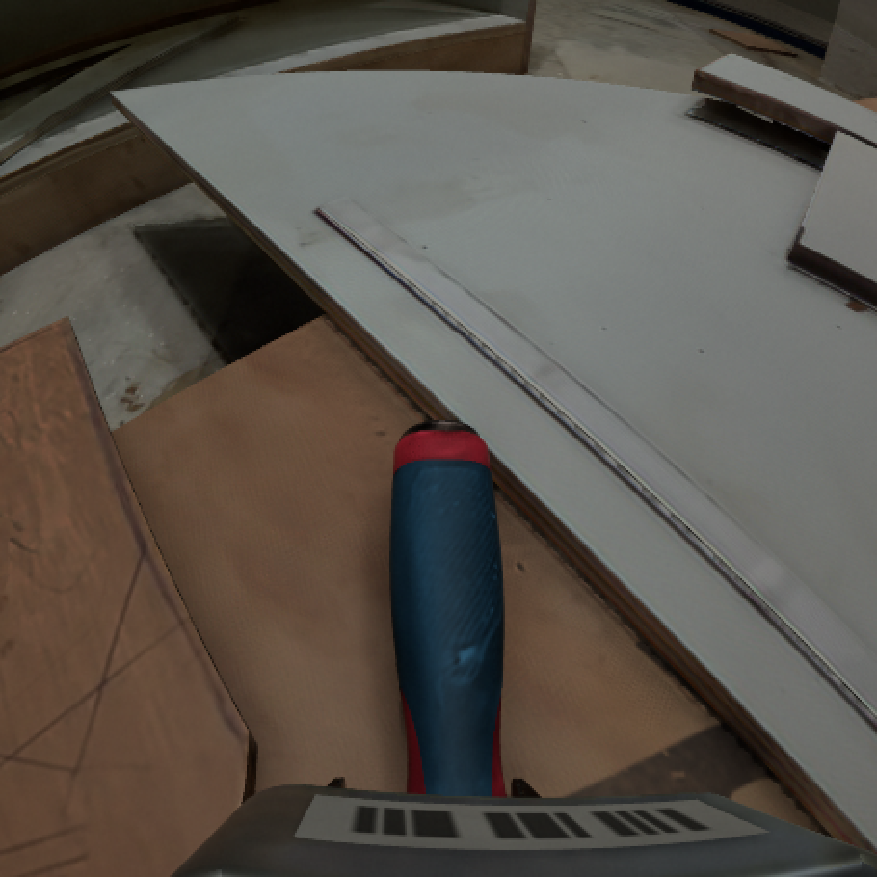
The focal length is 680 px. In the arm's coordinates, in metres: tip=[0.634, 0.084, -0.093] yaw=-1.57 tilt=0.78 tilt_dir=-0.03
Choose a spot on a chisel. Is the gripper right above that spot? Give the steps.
Chisel: pixel (463, 662)
Going straight down, the gripper lands at: (427, 790)
Error right in the picture ≈ 0.009 m
Error up in the picture ≈ 0.030 m
Picture right, in the arm's axes = (cos(yaw), sin(yaw)) = (cos(-1.57), sin(-1.57)) = (0.001, -1.000)
Picture up, in the arm's axes = (-sin(yaw), cos(yaw)) = (1.000, 0.001)
Move = error right * picture right + error up * picture up = 0.009 * (0.001, -1.000) + 0.030 * (1.000, 0.001) = (0.030, -0.009) m
Target = tip + move = (0.634, 0.084) + (0.030, -0.009) = (0.664, 0.075) m
Distance to move = sqrt(0.030^2 + (-0.009)^2) = 0.031 m
Lined up (within 0.02 m)? 0.031 >= 0.02, so no
